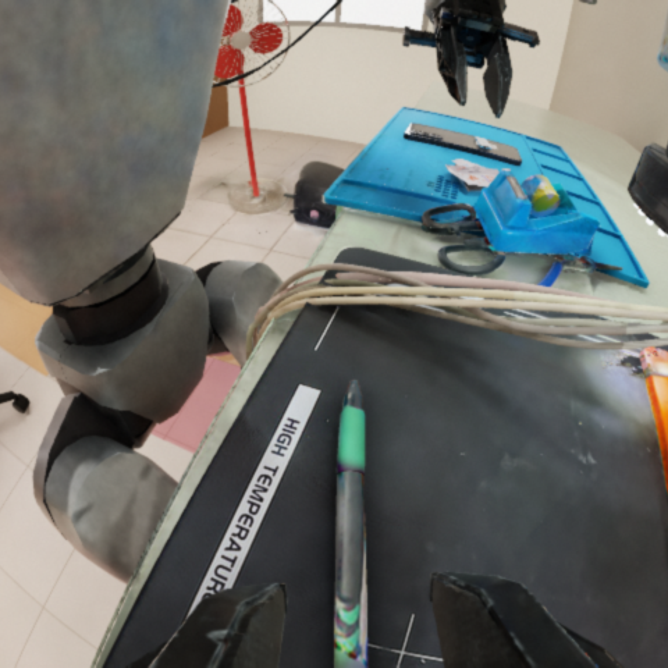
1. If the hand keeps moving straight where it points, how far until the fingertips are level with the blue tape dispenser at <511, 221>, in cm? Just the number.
15.5
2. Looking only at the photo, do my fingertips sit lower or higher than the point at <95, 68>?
lower
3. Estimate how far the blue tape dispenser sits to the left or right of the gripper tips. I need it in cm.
10.9 to the right
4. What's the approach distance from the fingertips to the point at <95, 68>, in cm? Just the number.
1.7
